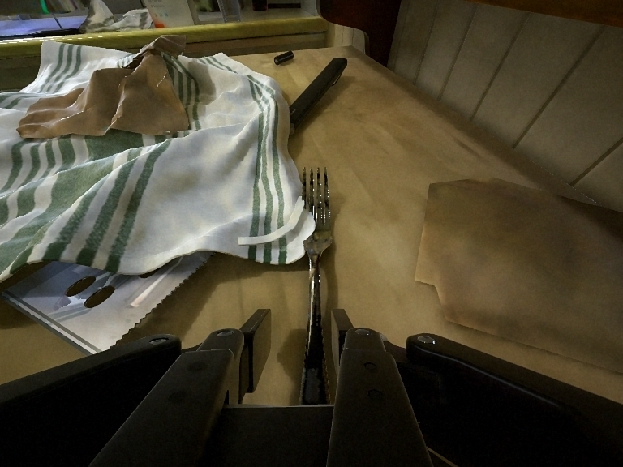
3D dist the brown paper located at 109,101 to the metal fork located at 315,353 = 352 mm
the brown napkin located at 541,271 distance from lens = 150 mm
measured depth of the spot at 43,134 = 236 mm
